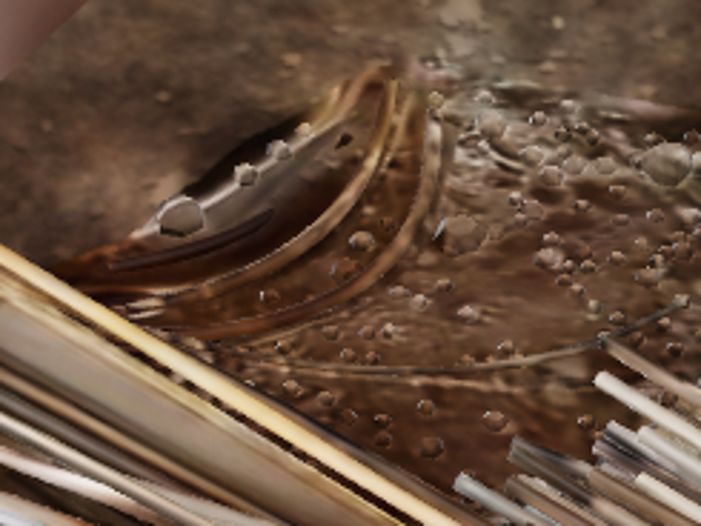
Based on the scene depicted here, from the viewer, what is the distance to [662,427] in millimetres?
2514

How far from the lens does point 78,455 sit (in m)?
2.413

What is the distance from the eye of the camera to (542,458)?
2.497 m

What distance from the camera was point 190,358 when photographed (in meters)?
2.462

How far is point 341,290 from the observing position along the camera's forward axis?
258.4 centimetres

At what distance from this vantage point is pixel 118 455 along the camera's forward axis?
2.453 m

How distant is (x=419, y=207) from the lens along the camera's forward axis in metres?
2.614
